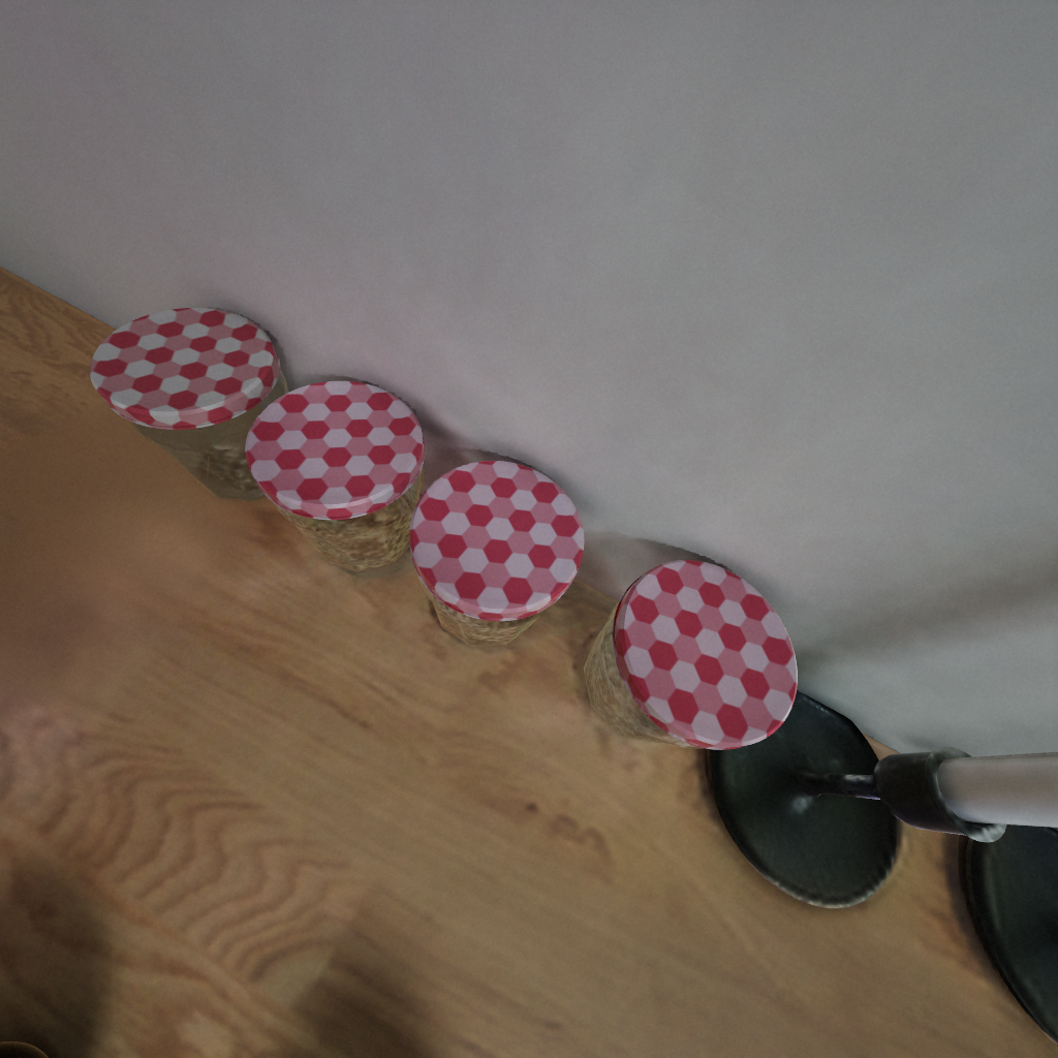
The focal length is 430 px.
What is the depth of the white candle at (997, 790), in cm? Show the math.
Physical span ≈ 2.5 cm
Edge pixels: (997, 755), (997, 823)
Apparent span = 823 − 755 = 68 px
Depth = focal length × physical span / apparent span = 430 × 2.5 / 68 = 15.8 cm
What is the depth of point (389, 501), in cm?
21.8
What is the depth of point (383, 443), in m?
0.23
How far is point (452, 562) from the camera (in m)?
0.20
